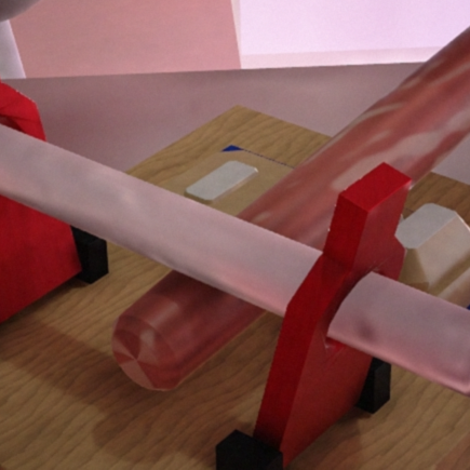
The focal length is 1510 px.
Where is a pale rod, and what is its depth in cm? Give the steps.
Pixel: (257, 272)
Edge pixels: (123, 248), (149, 183)
Size in pixels = √((149 − 123)² + (248 − 183)²) = 70 px
True size ≈ 2.2 cm
Distance from the camera = focal length × true size ÷ size in pixels = 1510 × 2.2 ÷ 70 = 47.5 cm
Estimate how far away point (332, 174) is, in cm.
50.9
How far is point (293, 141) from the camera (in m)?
0.646
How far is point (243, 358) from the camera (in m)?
0.512
